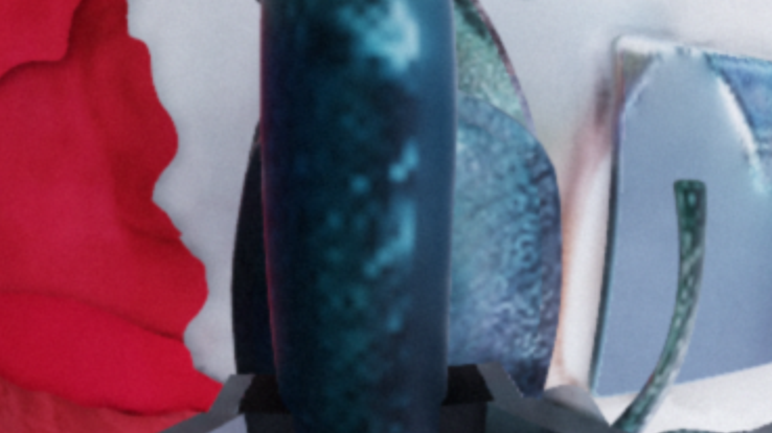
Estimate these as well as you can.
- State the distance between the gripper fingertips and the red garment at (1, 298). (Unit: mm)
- about 286 mm
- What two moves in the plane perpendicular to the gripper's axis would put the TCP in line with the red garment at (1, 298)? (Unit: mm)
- 241 mm left / 33 mm down
